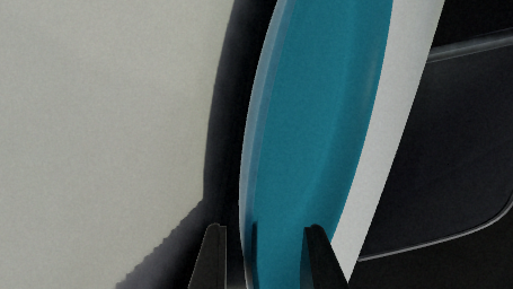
Operator: How far does the hand need to go straight ahead to be even with the spot at pixel (308,176)? Roughly is fine. Tell me briefly.
Robot: Close to 2 inches.
Operator: Is the spot at pixel (308,176) to the gripper's left or to its right? Tell me briefly.
Robot: Right, I think.
Operator: Say whether the spot at pixel (270,57) is less than 2 inches from the pincer tips. True or false?
Robot: True
